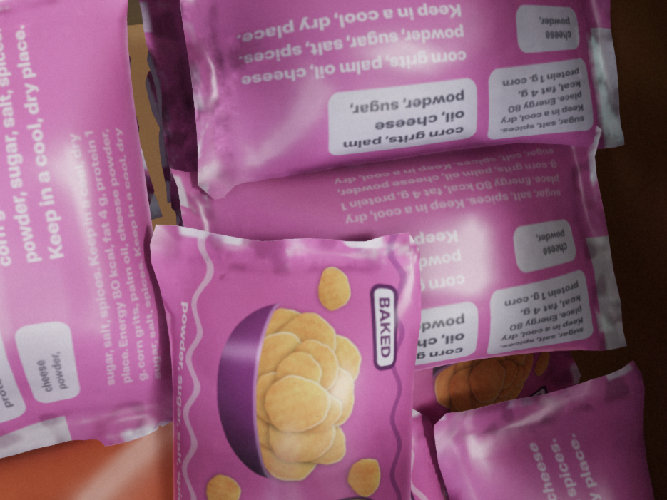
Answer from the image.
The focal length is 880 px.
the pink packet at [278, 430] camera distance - 220 millimetres.
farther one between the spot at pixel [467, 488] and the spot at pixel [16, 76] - The spot at pixel [467, 488].
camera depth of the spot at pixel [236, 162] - 251 millimetres.
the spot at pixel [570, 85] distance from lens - 264 millimetres.
